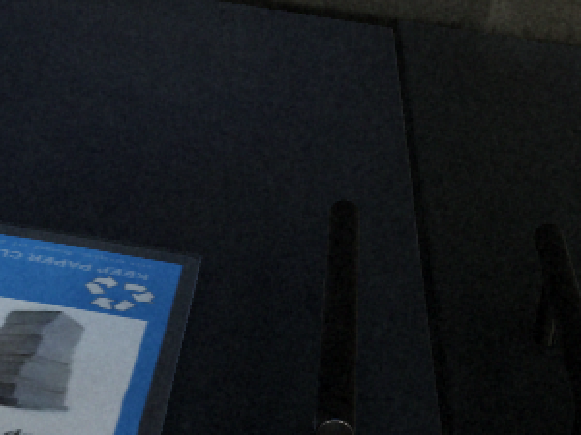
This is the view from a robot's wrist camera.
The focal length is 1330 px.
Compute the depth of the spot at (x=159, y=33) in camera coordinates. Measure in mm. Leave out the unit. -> 791
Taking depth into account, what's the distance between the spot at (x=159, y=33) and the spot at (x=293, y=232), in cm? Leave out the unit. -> 26.8
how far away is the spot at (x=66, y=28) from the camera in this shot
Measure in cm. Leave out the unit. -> 77.4
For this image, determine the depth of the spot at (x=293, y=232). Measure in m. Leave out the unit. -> 0.563
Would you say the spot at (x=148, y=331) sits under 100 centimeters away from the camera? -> Yes.
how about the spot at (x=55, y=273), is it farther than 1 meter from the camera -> No.
